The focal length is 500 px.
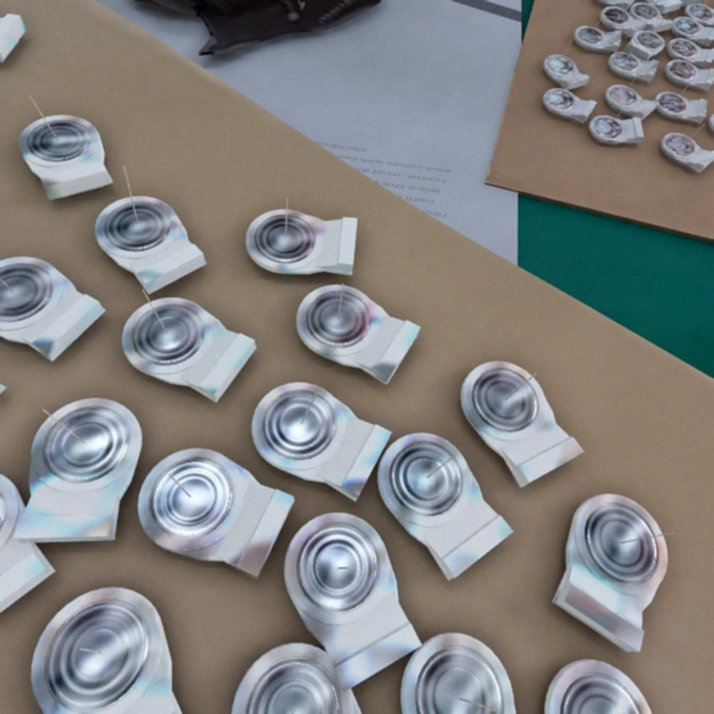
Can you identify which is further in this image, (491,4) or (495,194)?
(491,4)

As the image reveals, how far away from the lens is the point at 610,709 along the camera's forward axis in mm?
92

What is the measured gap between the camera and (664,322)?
0.809 feet

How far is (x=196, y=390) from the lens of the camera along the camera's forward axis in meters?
0.117

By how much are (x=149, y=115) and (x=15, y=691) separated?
0.493 ft

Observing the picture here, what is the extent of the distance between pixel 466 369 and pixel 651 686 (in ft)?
0.248

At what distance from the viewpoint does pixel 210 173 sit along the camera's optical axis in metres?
0.148

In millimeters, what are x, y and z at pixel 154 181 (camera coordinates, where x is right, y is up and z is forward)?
(-59, 51, 144)

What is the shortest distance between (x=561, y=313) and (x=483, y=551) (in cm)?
7.2

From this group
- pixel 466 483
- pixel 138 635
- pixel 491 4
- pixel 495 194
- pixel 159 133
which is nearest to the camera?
pixel 138 635

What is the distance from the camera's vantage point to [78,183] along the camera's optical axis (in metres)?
0.132

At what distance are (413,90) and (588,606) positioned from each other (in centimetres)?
29.8

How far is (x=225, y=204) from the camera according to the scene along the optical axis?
0.144 meters

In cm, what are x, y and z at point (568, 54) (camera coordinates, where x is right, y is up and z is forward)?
(13.9, 19.9, 32.6)

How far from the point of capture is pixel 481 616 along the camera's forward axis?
102 mm

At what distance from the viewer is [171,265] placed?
0.403 ft

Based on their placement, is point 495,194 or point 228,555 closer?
point 228,555
